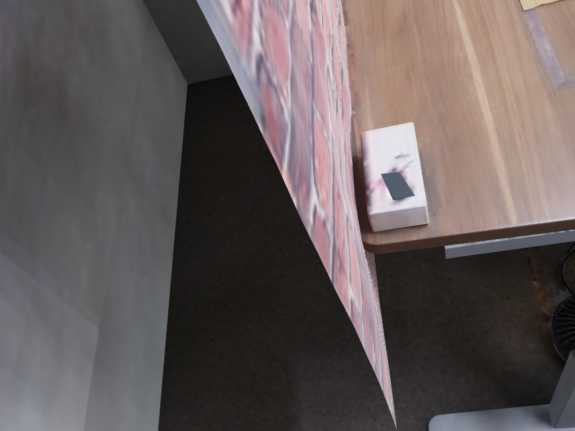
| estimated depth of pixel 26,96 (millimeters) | 1311 |
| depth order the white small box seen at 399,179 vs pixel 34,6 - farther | pixel 34,6 |
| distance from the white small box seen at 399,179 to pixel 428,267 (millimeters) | 996 |
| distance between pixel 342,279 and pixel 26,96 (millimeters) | 1073 |
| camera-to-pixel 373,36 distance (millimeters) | 985 |
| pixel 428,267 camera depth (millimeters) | 1686 |
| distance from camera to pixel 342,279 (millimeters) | 520 |
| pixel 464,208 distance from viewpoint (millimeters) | 754 |
